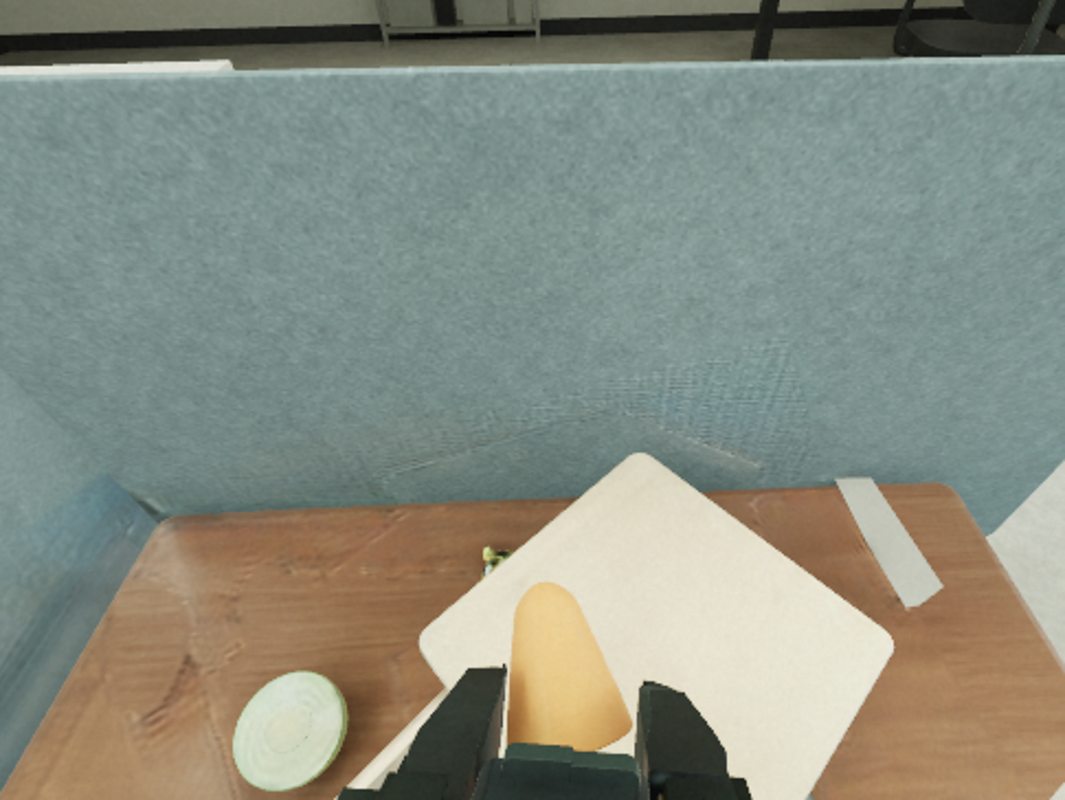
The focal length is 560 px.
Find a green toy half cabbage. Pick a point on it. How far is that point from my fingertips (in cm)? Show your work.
Where the fingertips would meet: pixel (569, 704), depth ≈ 15.9 cm
Green toy half cabbage: pixel (273, 732), depth ≈ 27.5 cm
Forward = object depth - fingertip depth = 27.5 - 15.9 = 11.6 cm
Right of the fingertips ≈ -14.7 cm
Down from the fingertips ≈ 8.1 cm
Total distance = √(forward² + right² + down²) = √(11.6² + (-14.7)² + 8.1²) = 20.4 cm
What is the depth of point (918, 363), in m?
0.342
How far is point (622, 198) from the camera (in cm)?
26.0
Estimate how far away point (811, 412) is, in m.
0.370
